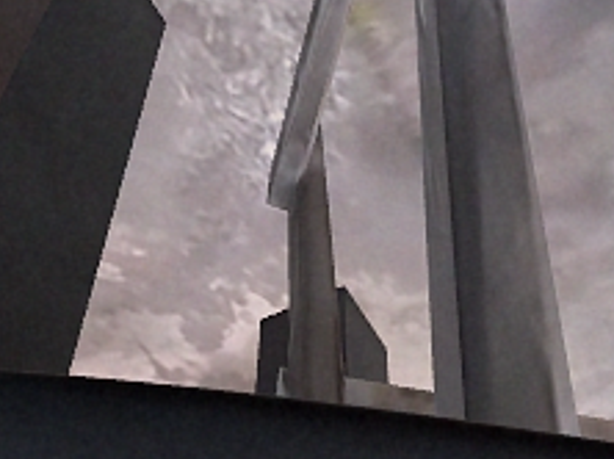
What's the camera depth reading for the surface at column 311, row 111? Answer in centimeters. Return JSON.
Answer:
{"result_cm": 86.0}
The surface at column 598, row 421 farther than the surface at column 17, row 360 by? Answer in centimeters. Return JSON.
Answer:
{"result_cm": 13.9}
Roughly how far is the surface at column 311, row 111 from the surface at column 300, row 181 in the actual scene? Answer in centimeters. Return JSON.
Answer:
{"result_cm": 8.3}
